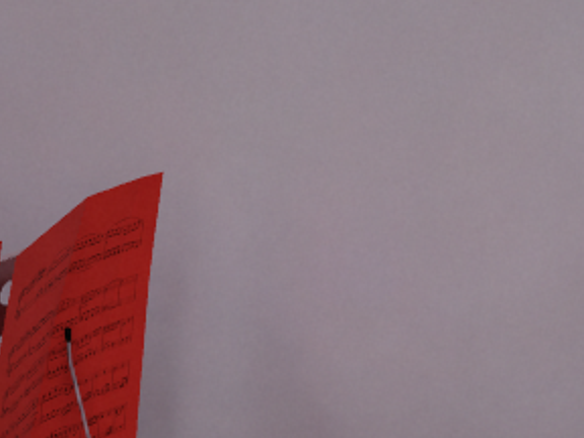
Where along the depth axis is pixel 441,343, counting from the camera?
approximately 1.64 metres
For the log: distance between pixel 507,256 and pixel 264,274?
approximately 0.22 metres
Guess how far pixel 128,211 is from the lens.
approximately 1.51 metres
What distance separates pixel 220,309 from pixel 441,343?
approximately 0.20 metres
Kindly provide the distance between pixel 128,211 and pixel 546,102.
approximately 0.35 metres
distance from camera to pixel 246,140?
approximately 1.60 metres
